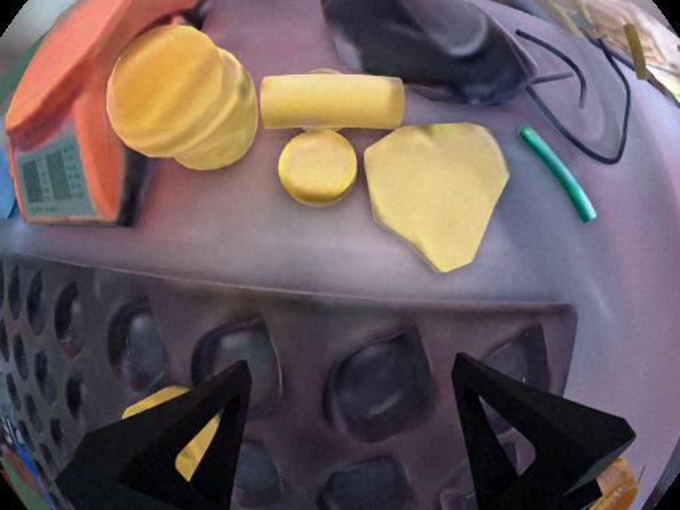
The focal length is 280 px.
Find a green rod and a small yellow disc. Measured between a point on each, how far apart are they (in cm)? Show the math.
Green rod: at (538, 146), depth ≈ 18.2 cm
Small yellow disc: at (311, 162), depth ≈ 18.8 cm
Offset across the image ≈ 19.1 cm
Depth offset = 18.8 − 18.2 = 0.6 cm
Distance = √(offset across the image² + depth offset²) = √(19.1² + 0.6²) = 19.1 cm
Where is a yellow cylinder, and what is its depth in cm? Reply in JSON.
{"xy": [291, 106], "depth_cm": 15.6}
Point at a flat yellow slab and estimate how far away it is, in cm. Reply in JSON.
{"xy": [432, 197], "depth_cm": 18.1}
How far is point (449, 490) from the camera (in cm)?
17.0
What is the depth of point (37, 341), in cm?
18.7
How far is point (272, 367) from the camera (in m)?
0.19
